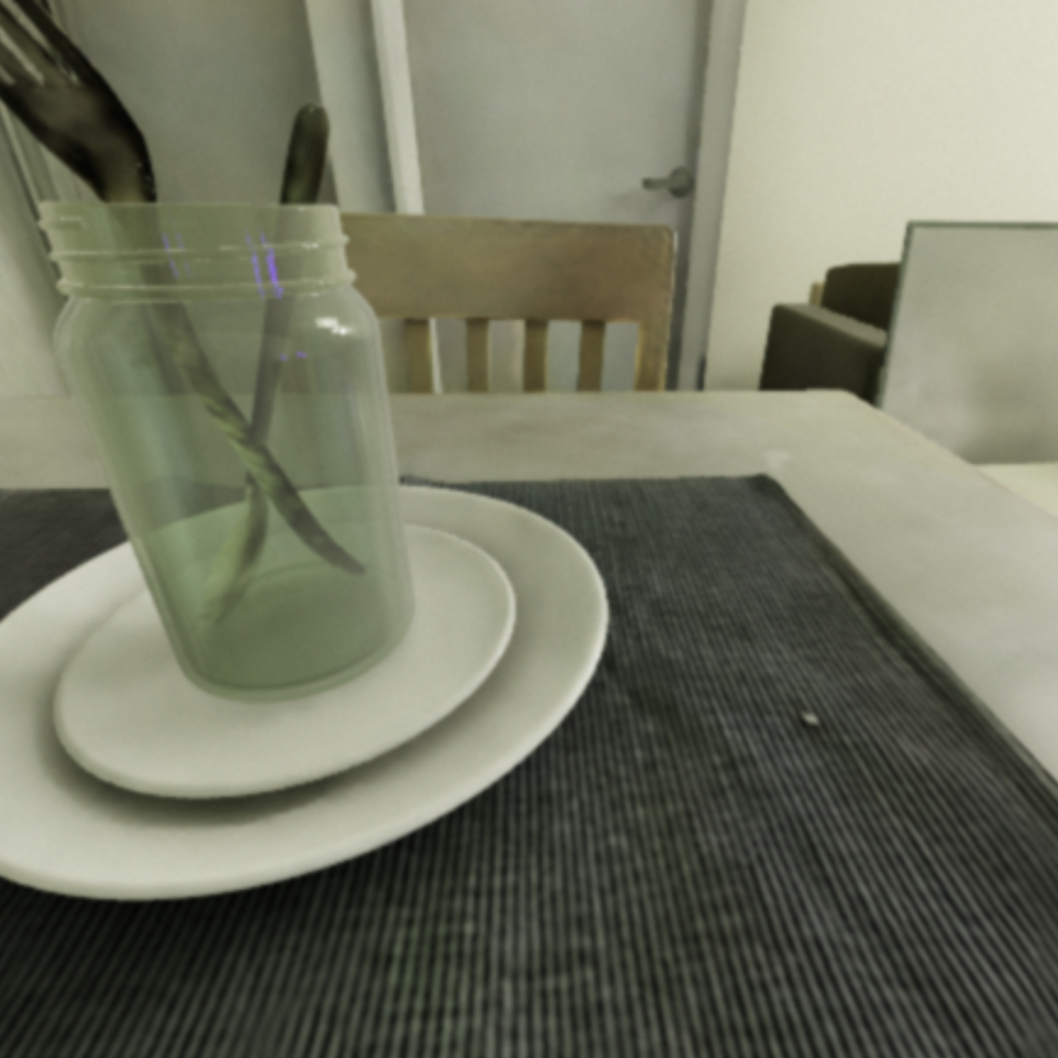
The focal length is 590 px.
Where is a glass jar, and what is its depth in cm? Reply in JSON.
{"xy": [255, 355], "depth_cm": 13.2}
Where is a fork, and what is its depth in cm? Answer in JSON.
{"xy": [108, 169], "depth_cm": 11.7}
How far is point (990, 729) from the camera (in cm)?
18.8
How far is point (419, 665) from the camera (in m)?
0.193
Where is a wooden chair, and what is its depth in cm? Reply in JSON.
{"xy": [538, 279], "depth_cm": 63.2}
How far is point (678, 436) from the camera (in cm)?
43.8
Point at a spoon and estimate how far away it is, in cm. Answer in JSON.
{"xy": [311, 123], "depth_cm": 13.4}
